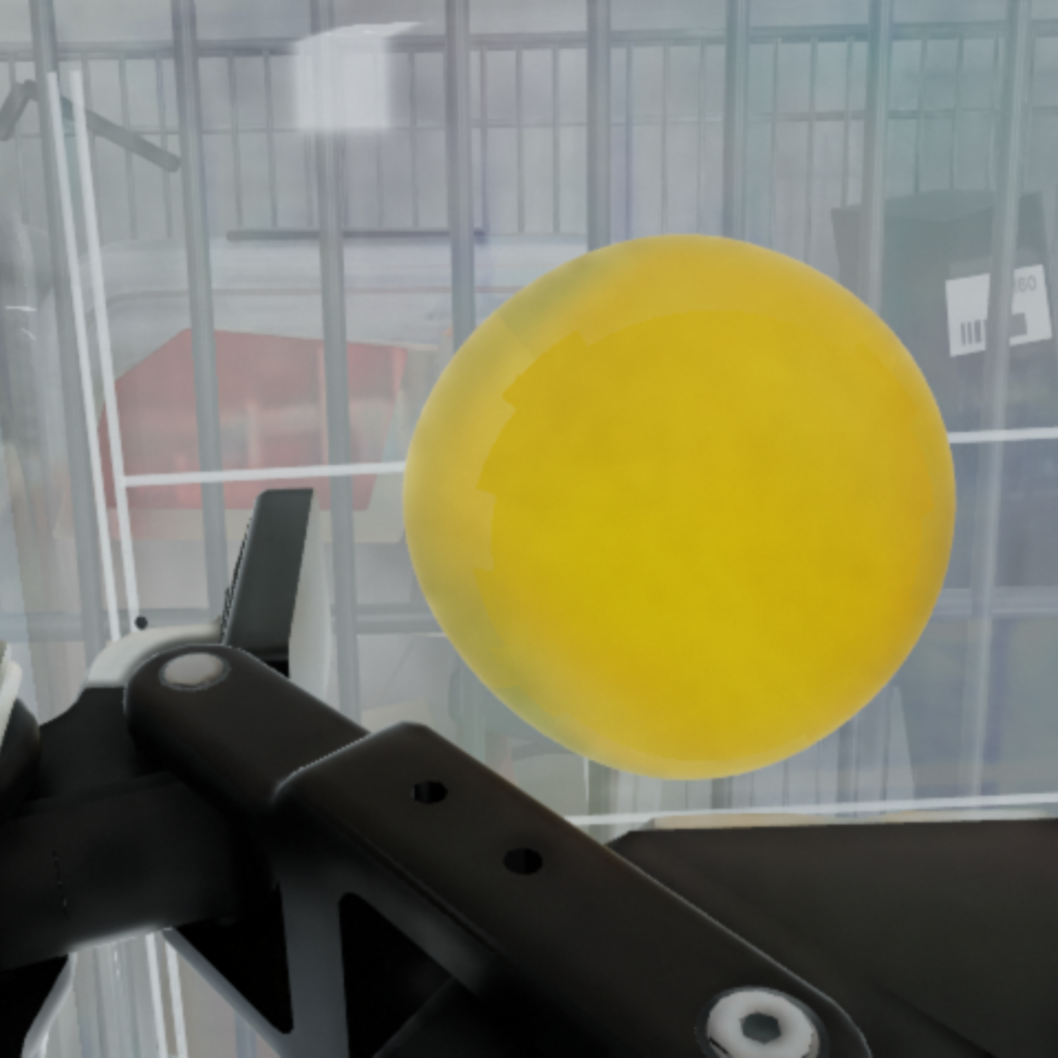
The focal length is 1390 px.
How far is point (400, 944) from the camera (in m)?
0.100
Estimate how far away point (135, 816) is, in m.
0.111
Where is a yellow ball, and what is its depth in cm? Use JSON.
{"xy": [688, 490], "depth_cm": 14.4}
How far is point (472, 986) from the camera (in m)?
0.083
